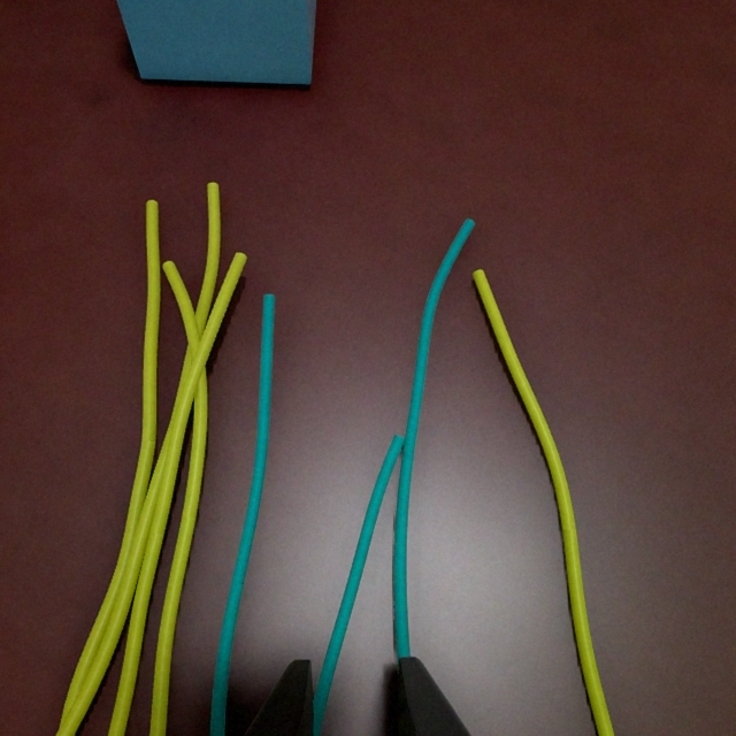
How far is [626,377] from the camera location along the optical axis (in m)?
0.138

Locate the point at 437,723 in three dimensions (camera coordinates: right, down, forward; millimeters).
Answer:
(9, 44, 80)

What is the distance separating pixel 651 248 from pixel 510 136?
4.5cm

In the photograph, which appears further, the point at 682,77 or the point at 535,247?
the point at 682,77

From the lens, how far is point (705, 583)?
0.121m

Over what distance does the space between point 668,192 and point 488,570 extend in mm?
101

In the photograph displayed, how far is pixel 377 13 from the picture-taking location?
17.9 centimetres

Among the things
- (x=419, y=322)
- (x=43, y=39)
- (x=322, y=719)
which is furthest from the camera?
(x=43, y=39)

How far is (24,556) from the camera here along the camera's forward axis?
12.0cm

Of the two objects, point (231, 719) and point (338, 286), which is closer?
point (231, 719)

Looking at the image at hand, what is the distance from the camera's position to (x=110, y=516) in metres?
0.124

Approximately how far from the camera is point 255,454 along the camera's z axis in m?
0.127

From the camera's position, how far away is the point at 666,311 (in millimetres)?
144

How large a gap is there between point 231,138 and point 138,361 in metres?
0.062

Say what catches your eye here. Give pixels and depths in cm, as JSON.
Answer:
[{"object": "yellow wire", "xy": [162, 702], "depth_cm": 10.9}, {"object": "teal wire", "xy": [400, 580], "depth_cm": 11.7}]

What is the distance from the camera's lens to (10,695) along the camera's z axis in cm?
11.1

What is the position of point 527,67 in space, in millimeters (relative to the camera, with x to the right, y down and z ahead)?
(42, -80, 173)

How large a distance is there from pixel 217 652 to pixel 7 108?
0.140 meters
